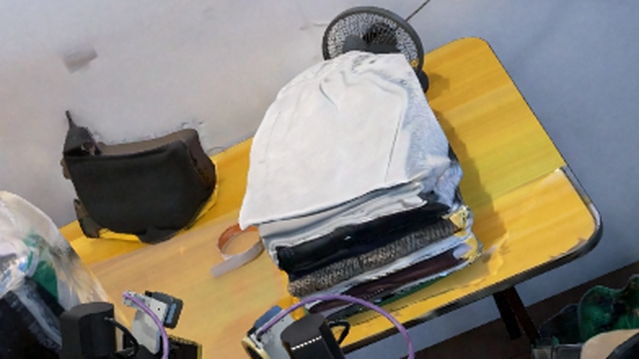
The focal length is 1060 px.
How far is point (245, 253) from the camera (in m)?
1.674
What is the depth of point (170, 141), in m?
1.768
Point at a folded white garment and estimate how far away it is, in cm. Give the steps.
Pixel: (328, 123)
Opposite edges: (247, 172), (431, 112)
Size in the image = sqrt((431 - 247)^2 + (172 - 112)^2) = 194 px
Actual size: about 26.6 cm
Distance = focal length * actual size / size in the image = 1060 * 26.6 / 194 = 145.3 cm
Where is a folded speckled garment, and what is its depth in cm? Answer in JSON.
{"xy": [307, 286], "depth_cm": 144.6}
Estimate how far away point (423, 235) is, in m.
1.406
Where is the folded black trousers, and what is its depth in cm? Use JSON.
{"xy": [321, 243], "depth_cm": 140.1}
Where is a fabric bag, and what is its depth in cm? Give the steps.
Pixel: (139, 190)
Opposite edges: (63, 173), (214, 188)
Size in the image = sqrt((214 - 63)^2 + (188 - 173)^2) = 152 px
Actual size: about 26.3 cm
Distance = focal length * actual size / size in the image = 1060 * 26.3 / 152 = 183.4 cm
